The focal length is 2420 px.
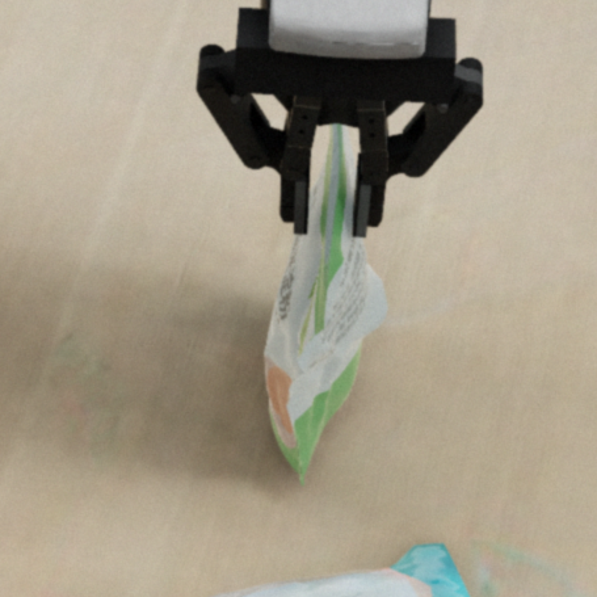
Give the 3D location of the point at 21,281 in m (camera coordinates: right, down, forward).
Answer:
(-0.154, -0.010, 1.347)

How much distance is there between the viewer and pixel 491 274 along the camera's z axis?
136.3 centimetres

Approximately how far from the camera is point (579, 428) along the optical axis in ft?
4.227

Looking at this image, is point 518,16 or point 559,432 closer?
point 559,432

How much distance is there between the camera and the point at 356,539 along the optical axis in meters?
1.232

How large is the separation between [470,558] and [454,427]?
0.087 metres

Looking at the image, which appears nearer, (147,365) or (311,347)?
(311,347)

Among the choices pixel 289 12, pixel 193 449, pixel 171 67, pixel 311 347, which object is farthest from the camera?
pixel 171 67

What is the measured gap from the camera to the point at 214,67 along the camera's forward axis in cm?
109.7

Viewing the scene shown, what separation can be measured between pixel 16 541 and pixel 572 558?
28.2cm

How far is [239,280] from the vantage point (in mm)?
1354

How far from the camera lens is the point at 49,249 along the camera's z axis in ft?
4.477

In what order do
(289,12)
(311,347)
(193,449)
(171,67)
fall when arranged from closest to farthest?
(289,12) → (311,347) → (193,449) → (171,67)

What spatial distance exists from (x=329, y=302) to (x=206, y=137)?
30.9 cm

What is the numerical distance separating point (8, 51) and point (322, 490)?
1.263 feet

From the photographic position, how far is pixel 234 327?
1.329m

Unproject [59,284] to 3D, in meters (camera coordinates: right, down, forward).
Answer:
(-0.133, -0.008, 1.347)

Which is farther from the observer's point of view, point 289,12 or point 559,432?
point 559,432

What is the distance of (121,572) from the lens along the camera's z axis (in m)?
1.213

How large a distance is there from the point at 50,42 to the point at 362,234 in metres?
0.392

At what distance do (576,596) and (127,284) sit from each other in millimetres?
313

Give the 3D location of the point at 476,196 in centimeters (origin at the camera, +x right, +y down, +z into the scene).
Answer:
(10.3, -5.9, 140.6)

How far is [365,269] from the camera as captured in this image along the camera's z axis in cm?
121.0
